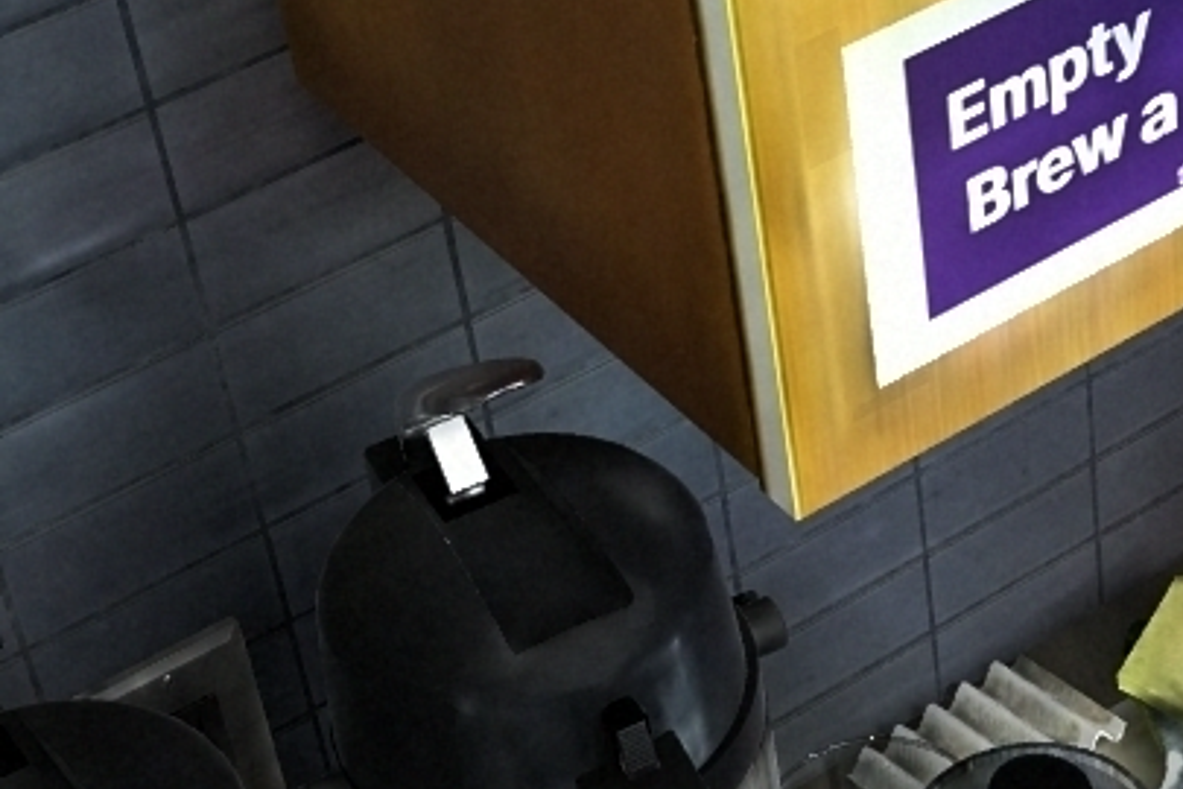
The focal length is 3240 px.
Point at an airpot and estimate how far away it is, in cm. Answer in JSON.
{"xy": [530, 600], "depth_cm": 102.3}
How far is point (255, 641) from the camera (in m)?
1.240
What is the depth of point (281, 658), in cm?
125.2
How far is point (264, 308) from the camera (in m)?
1.168
